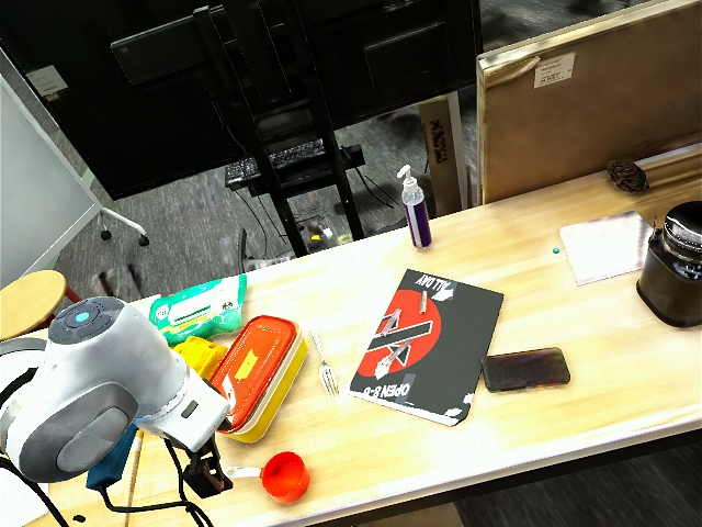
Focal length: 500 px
Operator: Please compute the straight-line distance between the white paper at column 603, row 240 and the red measuring cup at column 279, row 474. Give it in cm. Reply in plain English.
Robot: It comes to 76.2 centimeters.
Operator: Which is closer to where the photo was taken from, the red measuring cup at column 279, row 474 or the surface at column 606, row 148? Reply in plain English.
Robot: The red measuring cup at column 279, row 474, I think.
Operator: How much distance lies between the surface at column 407, row 370 and the black phone at column 540, row 367, point to point? Give it in cm. Reply in plain English.
Robot: 22.8 centimeters
Operator: From the camera's point of view, is the white paper at column 603, row 240 or the black phone at column 540, row 367 farther away? Reply in plain English.
Robot: It's the white paper.
Operator: Is the surface at column 71, row 343 more in the foreground than the surface at column 539, row 157?
Robot: Yes
Operator: Which is closer to where the photo was taken from, the surface at column 529, row 64 or the surface at column 318, row 279? Reply in plain English.
Robot: Looks like the surface at column 529, row 64.
